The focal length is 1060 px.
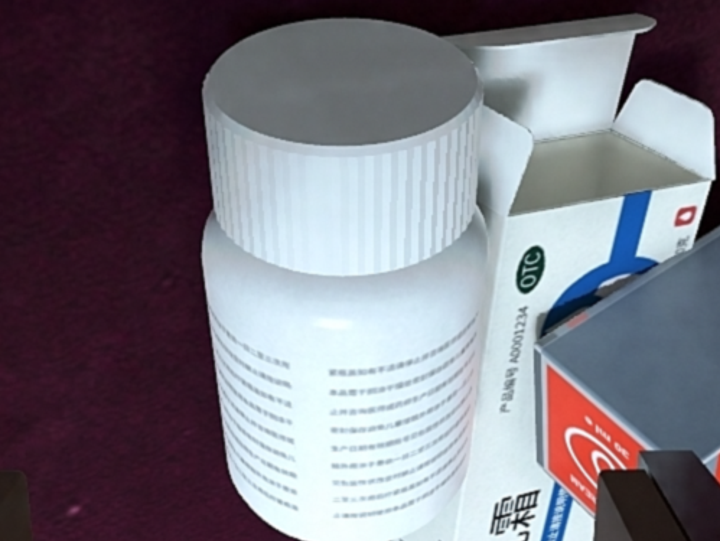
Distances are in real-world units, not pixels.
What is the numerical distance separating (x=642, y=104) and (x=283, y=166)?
6.3cm

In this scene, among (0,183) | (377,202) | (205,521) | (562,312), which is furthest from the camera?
(205,521)

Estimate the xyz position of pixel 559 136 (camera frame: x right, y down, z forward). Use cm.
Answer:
(2.8, -1.9, 14.7)

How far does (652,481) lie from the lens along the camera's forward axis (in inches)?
2.69

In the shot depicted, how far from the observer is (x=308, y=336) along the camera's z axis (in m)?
0.11

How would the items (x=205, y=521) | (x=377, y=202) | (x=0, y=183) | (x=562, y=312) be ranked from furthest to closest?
(x=205, y=521), (x=562, y=312), (x=0, y=183), (x=377, y=202)

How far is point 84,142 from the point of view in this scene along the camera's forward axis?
0.12m

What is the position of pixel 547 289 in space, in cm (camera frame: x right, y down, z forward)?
(2.5, 0.3, 14.0)

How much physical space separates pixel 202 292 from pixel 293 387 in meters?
0.03

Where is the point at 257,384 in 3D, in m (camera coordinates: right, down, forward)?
(-0.012, 0.013, 0.119)

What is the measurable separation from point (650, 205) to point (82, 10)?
74 mm

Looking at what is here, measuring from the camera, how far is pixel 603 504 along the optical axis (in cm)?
6.9

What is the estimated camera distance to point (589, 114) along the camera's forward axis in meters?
0.15

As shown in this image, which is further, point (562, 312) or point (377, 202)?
point (562, 312)

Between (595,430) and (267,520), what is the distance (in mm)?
43

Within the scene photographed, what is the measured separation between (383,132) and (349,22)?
2.4cm

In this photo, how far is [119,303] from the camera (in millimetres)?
139

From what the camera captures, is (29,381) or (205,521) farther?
(205,521)

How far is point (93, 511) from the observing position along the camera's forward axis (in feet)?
0.52

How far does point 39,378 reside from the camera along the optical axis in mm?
142

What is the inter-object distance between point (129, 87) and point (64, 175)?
1.3 cm

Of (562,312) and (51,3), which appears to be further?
(562,312)

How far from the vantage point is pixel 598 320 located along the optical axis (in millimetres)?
139
